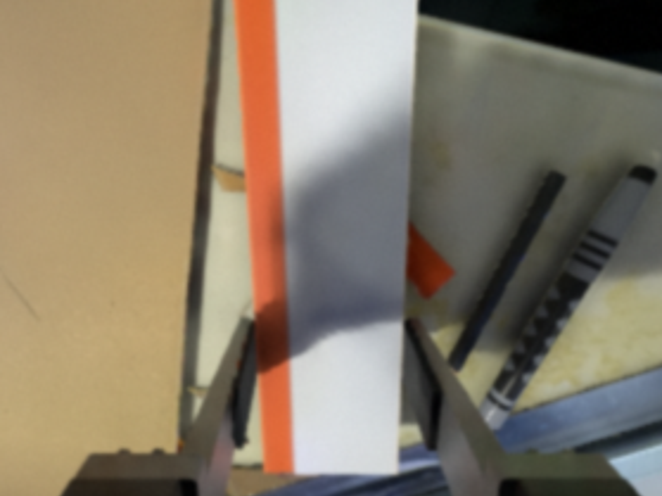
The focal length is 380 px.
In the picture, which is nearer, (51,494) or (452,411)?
(452,411)

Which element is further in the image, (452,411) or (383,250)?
(383,250)

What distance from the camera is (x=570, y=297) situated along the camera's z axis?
17.1cm

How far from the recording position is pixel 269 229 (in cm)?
14.2

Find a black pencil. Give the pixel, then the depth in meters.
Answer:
[527, 233], 0.165 meters

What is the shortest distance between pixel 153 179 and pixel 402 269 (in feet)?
0.338

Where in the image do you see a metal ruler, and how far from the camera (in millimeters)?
(601,418), 206 millimeters

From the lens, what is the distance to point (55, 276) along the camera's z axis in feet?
0.513

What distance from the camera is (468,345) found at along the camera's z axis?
182 millimetres

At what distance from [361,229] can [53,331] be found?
14.0 cm

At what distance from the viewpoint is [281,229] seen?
142mm

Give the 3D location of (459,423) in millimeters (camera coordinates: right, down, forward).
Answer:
(34, 46, 114)

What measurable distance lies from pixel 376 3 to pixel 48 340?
18.7cm

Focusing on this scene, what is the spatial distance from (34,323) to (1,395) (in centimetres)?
4.1

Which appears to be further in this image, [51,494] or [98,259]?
[51,494]

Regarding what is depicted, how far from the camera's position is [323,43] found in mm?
118

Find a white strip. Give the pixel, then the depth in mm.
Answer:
(328, 212), 140 mm

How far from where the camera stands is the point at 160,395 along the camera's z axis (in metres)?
0.179

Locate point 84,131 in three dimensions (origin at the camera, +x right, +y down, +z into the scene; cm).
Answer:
(-9.5, -4.6, 13.7)

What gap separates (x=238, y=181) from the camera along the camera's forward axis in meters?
0.154
